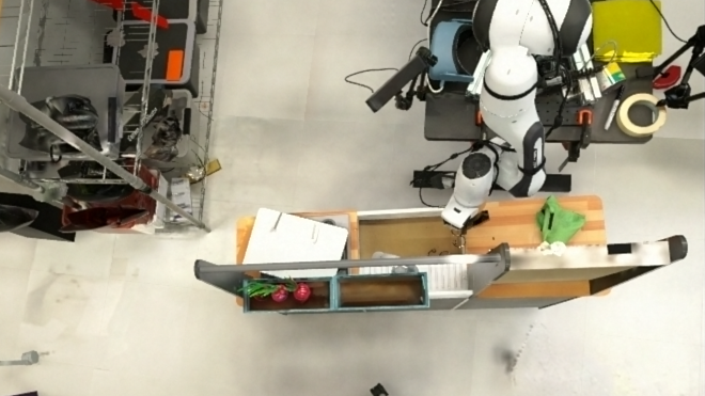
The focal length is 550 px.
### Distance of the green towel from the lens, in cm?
About 161 centimetres.

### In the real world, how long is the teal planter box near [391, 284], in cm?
I'd put the teal planter box near [391, 284] at 26 centimetres.

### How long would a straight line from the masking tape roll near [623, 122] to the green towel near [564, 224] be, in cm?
The distance is about 31 centimetres.

